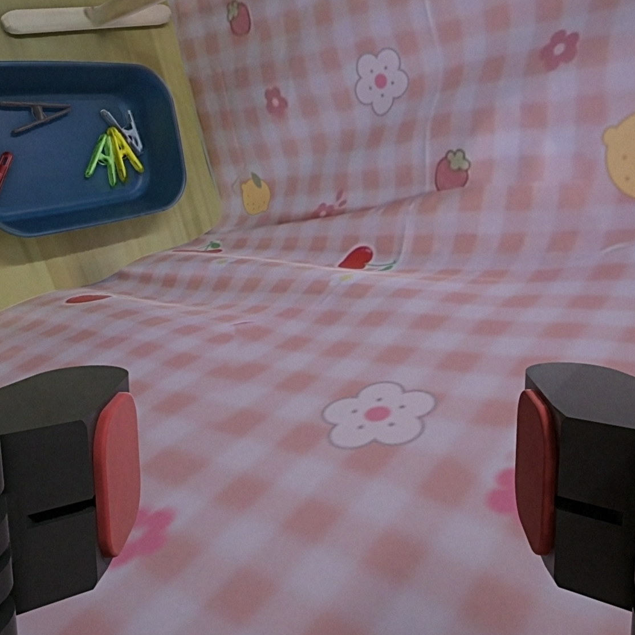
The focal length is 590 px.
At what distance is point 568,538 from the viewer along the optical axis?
12.4 centimetres

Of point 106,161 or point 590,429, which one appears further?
point 106,161

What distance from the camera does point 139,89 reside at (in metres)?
0.716

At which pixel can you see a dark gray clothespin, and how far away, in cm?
(43, 117), 64.9 cm

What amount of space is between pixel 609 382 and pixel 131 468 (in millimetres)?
120

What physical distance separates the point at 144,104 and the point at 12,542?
0.699 m

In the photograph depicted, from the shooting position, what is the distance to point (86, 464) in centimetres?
12.6

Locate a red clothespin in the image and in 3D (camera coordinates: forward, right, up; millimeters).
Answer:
(2, 169), at (626, -329, 155)

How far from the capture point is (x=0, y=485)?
107 mm

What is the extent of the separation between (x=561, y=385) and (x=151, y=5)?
64.6 cm

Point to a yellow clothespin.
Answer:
(119,141)

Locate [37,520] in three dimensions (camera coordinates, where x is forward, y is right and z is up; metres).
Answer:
(0.125, -0.057, -0.041)

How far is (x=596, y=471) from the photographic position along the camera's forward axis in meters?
0.119

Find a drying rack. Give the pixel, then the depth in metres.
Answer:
(142,3), 0.621 metres

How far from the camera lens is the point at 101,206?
0.712 meters

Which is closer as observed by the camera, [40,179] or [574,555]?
[574,555]

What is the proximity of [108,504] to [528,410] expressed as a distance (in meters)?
0.097

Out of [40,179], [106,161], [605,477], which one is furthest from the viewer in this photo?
[106,161]

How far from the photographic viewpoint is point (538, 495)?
131mm

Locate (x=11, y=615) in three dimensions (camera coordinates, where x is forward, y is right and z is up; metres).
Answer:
(0.112, -0.056, -0.054)

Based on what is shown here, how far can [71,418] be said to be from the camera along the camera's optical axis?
0.409 feet

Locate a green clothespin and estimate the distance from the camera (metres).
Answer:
(96, 154), 0.701 metres
